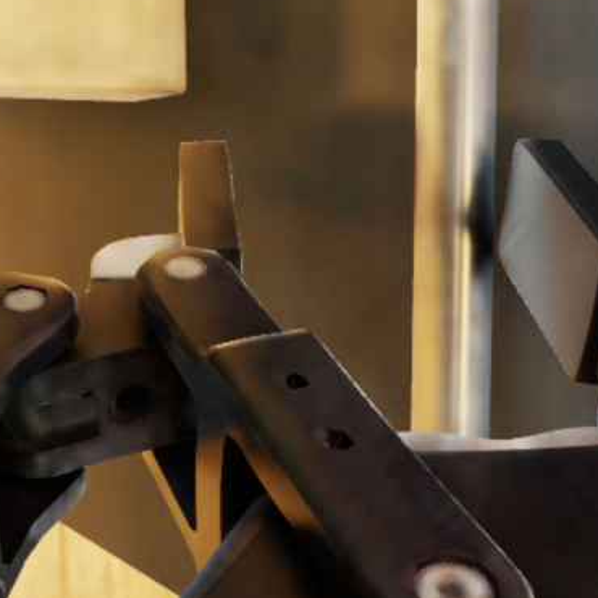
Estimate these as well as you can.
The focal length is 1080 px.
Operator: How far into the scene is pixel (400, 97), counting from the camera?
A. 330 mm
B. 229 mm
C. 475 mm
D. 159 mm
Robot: B
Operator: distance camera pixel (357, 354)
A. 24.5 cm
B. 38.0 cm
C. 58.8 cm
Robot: A
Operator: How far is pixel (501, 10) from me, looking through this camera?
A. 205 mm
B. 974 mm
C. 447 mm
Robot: A
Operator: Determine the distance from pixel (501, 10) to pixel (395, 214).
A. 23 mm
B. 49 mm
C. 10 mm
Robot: B
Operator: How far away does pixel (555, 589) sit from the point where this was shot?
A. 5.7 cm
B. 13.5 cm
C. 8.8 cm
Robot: C
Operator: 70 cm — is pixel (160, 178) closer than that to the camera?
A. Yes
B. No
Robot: A
